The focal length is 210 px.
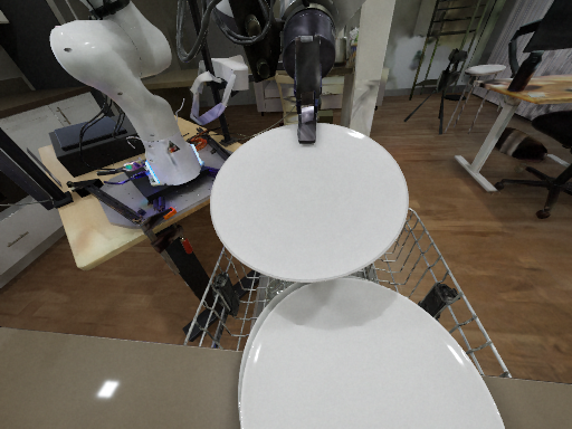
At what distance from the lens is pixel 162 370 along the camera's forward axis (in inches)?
8.70

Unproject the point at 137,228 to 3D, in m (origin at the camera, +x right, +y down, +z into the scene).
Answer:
(-0.423, 0.040, 0.593)

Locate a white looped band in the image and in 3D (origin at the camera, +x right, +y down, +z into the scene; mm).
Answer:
[238,80], at (-190, -534, 829)

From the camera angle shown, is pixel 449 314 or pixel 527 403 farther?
pixel 449 314

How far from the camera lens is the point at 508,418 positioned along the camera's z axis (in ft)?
0.578

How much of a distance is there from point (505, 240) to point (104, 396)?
2030 millimetres

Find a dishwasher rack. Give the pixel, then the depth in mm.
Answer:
(441,298), 427 mm

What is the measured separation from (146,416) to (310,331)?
17.1cm

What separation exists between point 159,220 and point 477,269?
1.684m

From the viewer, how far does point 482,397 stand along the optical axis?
0.540ft

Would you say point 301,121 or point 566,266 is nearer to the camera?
point 301,121

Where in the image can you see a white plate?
(264,209)

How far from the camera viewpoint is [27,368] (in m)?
0.232

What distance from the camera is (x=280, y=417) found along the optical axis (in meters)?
0.172

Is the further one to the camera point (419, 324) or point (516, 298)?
point (516, 298)

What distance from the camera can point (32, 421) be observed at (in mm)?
198

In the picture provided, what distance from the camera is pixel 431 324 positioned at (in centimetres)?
20.7

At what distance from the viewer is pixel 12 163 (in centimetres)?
63.6

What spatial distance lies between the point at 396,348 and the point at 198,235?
1658mm

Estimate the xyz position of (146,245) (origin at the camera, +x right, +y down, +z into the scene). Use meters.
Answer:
(-1.082, 0.239, 1.613)
